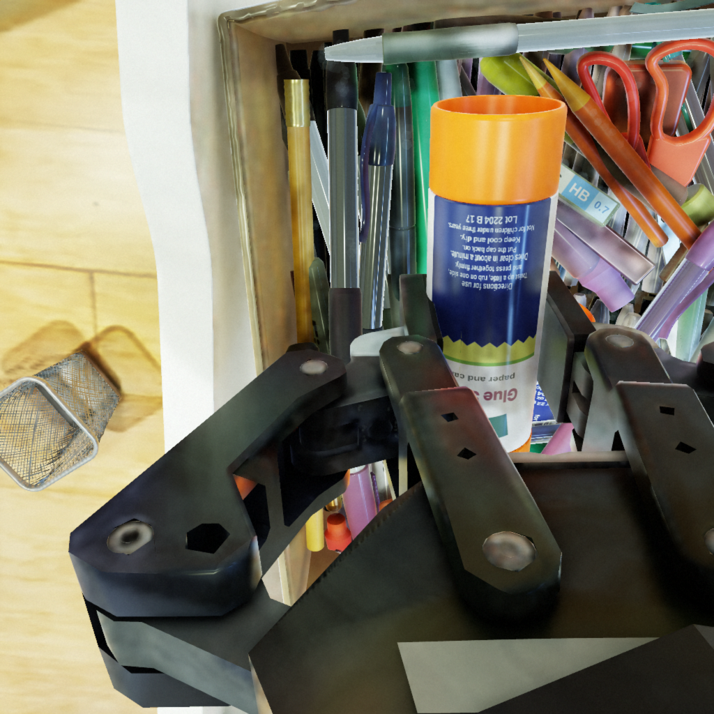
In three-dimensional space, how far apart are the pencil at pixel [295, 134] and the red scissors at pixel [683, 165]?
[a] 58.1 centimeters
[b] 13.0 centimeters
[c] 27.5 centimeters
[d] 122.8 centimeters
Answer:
[b]
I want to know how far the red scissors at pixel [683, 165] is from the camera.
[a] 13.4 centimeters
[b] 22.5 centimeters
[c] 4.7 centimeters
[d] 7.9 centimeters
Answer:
[b]
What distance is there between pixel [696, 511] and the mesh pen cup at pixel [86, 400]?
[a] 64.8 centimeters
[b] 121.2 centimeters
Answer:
[a]
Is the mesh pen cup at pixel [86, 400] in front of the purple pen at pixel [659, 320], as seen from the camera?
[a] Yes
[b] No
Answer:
[b]
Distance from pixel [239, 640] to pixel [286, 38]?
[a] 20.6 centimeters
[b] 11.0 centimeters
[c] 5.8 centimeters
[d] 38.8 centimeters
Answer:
[a]
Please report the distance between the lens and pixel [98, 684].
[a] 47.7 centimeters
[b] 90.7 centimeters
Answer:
[b]
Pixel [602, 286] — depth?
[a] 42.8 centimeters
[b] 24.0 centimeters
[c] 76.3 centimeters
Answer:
[b]
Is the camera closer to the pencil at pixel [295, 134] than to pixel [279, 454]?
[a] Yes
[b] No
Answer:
[b]
